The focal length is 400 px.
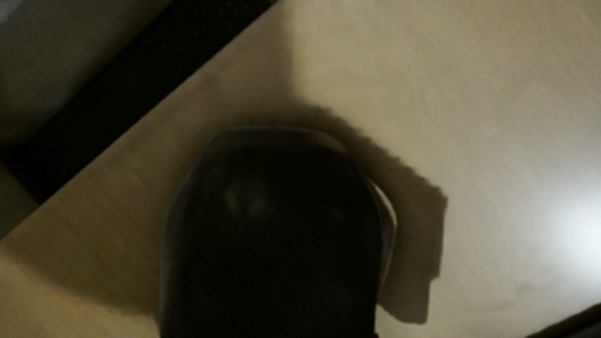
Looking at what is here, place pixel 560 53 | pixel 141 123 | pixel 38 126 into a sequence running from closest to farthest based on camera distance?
1. pixel 560 53
2. pixel 141 123
3. pixel 38 126

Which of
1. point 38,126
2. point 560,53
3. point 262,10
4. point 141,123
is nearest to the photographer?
point 560,53

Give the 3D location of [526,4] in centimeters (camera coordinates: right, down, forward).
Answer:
(5.6, -4.0, 9.8)

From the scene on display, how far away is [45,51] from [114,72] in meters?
0.213

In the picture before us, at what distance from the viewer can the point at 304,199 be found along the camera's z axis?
0.314ft

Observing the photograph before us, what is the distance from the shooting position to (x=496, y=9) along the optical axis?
3.89 inches

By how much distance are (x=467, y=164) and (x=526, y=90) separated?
0.078 feet

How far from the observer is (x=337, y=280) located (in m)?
0.091

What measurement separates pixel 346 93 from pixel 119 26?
84.5 cm

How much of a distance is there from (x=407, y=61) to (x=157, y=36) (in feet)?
2.965

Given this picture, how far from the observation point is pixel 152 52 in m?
0.910

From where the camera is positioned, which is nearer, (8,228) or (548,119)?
(548,119)

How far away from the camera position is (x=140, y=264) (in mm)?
136

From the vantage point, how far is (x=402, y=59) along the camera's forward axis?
0.346ft

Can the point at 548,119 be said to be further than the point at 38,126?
No

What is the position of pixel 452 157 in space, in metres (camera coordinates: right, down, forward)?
(0.042, -0.003, 0.109)

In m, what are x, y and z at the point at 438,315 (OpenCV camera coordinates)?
(0.044, 0.046, 0.122)

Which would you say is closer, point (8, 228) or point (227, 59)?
point (227, 59)

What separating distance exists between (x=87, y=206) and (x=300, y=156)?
0.262 ft

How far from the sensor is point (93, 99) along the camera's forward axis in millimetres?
963

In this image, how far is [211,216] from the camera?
3.80 inches

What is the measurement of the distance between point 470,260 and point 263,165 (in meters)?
0.069

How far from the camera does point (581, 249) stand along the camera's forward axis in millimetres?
110
